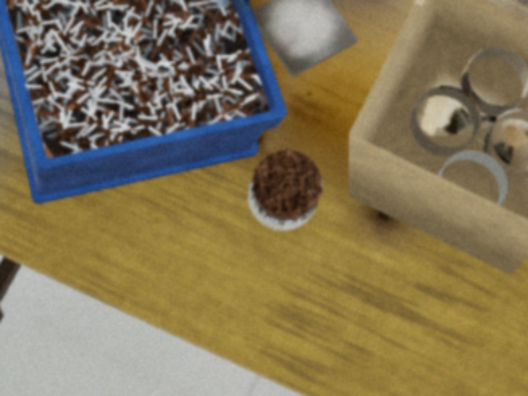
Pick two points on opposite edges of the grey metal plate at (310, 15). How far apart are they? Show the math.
True size ≈ 10.5 cm
Edges: (269, 45), (335, 9)
Apparent size = sqrt((335 - 269)^2 + (45 - 9)^2) = 75 px
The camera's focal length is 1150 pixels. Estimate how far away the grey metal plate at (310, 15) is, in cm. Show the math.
Distance from the camera = focal length * true size / apparent size = 1150 * 10.5 / 75 = 161.0 cm
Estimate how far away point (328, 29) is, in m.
1.53
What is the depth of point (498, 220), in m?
1.34
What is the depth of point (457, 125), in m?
1.47
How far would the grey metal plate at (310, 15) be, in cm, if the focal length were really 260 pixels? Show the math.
Distance from the camera = focal length * true size / apparent size = 260 * 10.5 / 75 = 36.4 cm
